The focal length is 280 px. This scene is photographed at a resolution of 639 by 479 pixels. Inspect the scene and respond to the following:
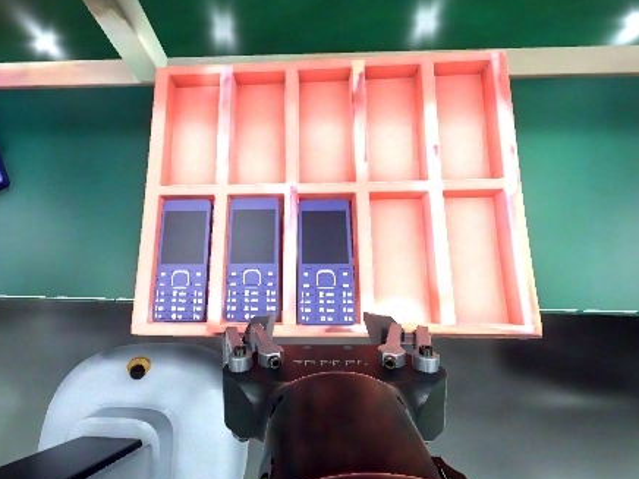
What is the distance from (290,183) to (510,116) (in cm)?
24.2

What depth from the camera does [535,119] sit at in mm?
382

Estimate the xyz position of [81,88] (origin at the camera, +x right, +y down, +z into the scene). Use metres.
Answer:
(-0.329, -0.200, 0.361)

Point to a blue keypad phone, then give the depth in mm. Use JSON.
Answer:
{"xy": [318, 232], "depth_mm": 291}

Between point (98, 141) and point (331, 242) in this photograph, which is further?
point (98, 141)

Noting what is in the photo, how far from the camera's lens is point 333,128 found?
34.3 centimetres

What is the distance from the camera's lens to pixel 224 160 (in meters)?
0.306

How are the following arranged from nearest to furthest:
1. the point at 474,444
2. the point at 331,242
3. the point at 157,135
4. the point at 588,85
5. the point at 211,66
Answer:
1. the point at 331,242
2. the point at 157,135
3. the point at 211,66
4. the point at 588,85
5. the point at 474,444

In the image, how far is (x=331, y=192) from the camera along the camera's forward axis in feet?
1.003

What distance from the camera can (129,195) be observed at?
1.058 feet

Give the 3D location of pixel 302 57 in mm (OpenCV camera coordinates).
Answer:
(-30, -229, 384)

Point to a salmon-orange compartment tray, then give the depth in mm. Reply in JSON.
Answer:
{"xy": [437, 265], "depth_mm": 288}

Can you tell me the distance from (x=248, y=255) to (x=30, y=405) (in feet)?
4.204

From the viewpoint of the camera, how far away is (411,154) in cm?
34.1

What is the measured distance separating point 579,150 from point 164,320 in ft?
1.644

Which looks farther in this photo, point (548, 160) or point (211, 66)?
point (548, 160)

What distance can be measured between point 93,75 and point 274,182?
0.978ft

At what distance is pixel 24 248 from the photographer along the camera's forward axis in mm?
295

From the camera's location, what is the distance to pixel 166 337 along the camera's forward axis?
37.21 inches
